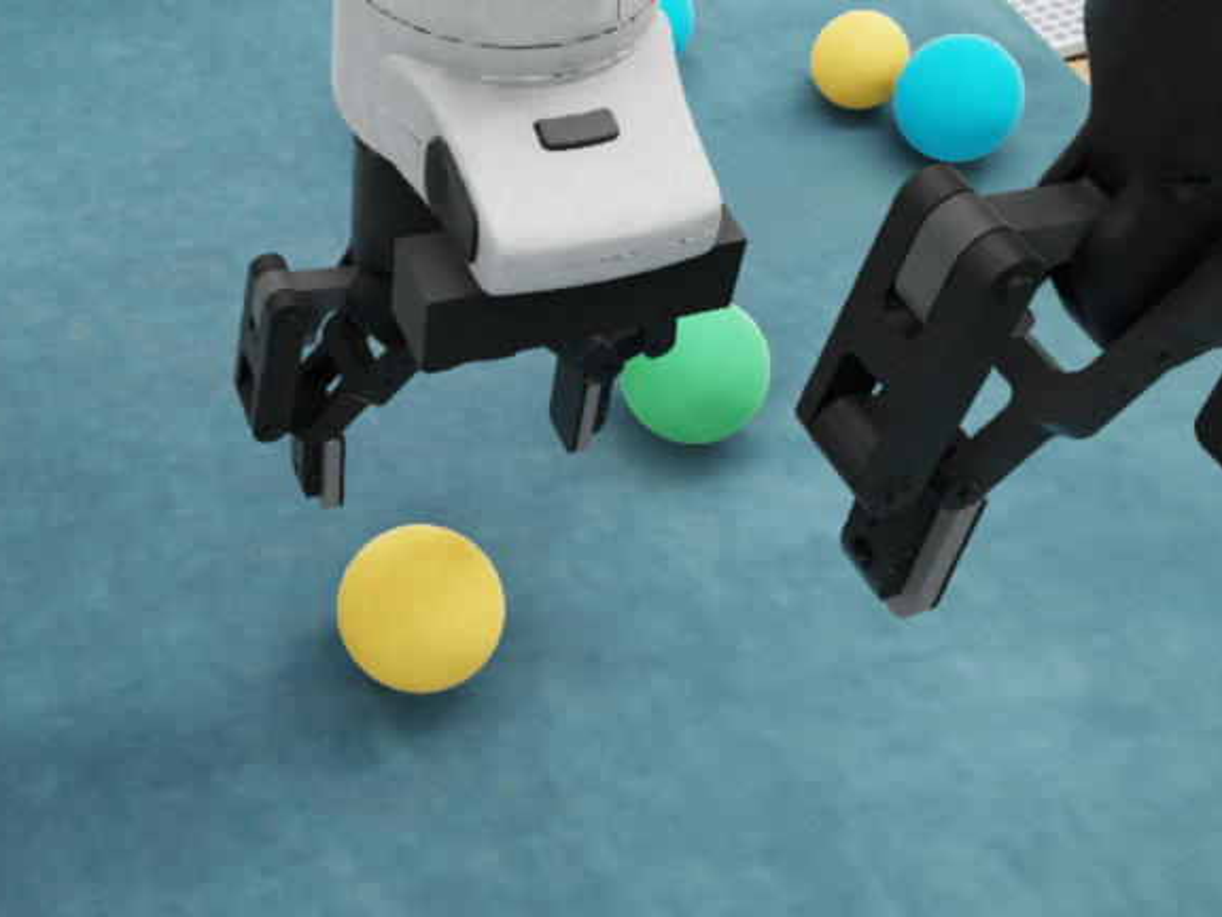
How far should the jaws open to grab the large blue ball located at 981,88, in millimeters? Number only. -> 62
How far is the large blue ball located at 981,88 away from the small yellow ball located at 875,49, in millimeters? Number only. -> 61
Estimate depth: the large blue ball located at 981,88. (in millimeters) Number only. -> 849
